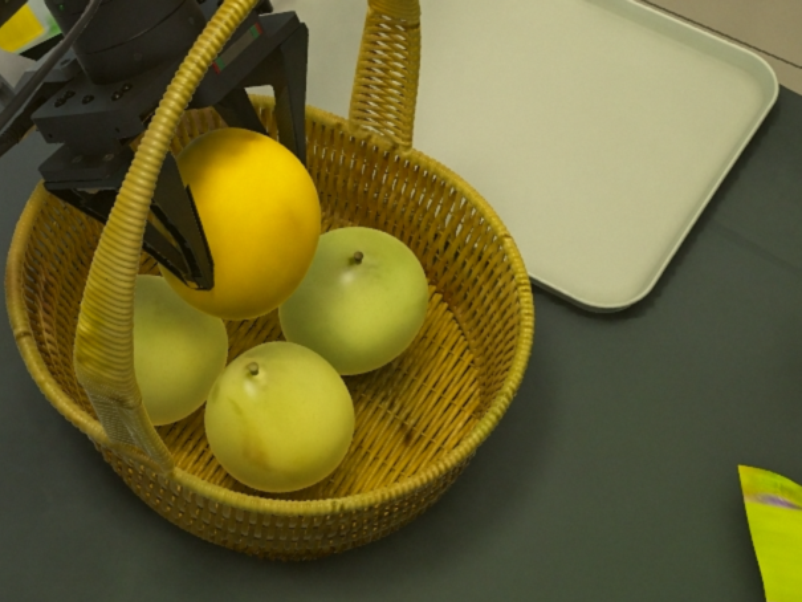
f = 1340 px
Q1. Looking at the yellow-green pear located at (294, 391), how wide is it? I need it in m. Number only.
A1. 0.073

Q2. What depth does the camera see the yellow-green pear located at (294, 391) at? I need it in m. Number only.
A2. 0.634

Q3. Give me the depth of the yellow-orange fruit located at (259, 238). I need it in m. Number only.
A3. 0.592

